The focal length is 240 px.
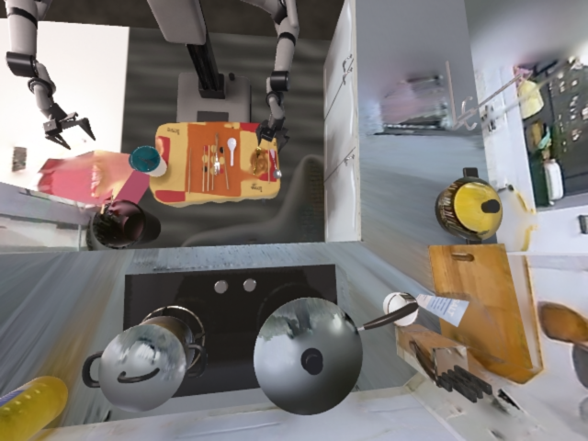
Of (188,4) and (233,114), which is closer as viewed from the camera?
(188,4)

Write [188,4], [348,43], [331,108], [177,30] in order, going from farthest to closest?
1. [331,108]
2. [348,43]
3. [177,30]
4. [188,4]

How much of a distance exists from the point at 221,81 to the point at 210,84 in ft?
0.300

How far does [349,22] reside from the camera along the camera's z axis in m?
1.260

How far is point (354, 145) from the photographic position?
45.41 inches

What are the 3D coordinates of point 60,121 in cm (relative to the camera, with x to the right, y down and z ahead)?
(-80.2, -33.9, 83.0)

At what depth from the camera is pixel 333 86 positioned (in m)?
1.552

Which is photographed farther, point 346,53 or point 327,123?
point 327,123

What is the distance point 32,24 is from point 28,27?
2.4 centimetres

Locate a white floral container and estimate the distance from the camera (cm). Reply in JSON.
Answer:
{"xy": [142, 155], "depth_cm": 110.0}

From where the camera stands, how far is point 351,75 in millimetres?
1214

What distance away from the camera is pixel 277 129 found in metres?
0.926

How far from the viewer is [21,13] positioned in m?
0.739

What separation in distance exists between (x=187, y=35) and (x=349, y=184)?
0.948 meters

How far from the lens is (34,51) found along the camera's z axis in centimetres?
75.4

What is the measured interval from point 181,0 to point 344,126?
2.801 ft

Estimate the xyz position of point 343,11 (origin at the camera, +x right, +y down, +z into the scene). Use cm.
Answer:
(27.9, -118.7, 137.5)

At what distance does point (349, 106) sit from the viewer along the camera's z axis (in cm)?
123.1
